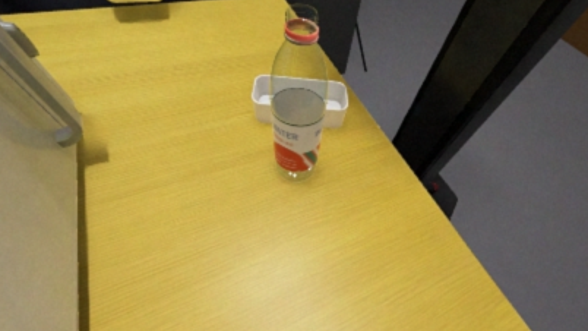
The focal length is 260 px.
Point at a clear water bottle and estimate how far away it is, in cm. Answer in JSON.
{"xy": [299, 123], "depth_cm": 28.2}
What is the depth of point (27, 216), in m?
0.23
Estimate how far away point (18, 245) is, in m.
0.21
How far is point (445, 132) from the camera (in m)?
0.59
